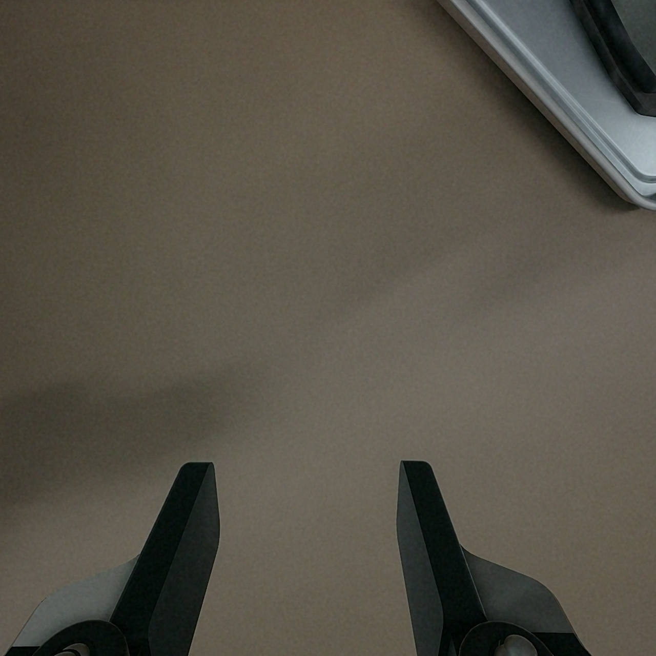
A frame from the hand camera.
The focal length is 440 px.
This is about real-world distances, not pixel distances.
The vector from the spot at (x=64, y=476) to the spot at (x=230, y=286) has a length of 4 inches.
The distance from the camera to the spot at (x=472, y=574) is 3 inches.
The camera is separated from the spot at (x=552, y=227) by 6 inches.
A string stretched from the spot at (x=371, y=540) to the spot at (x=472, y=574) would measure 5 inches.
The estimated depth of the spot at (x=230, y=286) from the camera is 6 inches.
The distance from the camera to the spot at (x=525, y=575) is 3 inches.
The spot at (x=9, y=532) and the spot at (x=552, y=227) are 9 inches apart.
